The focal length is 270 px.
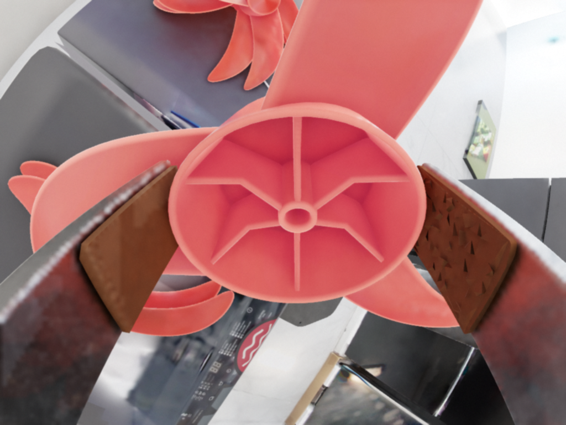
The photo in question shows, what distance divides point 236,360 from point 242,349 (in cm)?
2.6

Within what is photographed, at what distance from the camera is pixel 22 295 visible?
2.6 centimetres

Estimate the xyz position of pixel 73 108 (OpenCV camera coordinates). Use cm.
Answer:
(-28.2, -14.0, 27.4)

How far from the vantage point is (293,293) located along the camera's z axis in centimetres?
10.5

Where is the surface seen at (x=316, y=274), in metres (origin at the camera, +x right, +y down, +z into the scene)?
(0.014, 0.025, 0.109)

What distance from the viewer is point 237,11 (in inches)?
16.68

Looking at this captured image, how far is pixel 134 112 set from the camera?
32.7cm

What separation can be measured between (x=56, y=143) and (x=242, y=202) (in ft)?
1.11

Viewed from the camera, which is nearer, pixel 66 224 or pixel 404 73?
pixel 404 73

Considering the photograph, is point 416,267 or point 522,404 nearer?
point 522,404

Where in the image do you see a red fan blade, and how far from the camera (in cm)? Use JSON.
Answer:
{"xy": [150, 325], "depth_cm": 31.4}

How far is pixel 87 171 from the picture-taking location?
9.6 centimetres

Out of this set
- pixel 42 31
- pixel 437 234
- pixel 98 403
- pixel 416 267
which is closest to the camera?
pixel 437 234

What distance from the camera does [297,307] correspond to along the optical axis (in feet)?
3.81

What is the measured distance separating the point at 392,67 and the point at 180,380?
0.51 metres

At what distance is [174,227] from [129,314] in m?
0.03

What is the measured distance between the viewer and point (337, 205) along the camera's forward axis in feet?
0.33

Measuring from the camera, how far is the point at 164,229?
7.3 cm
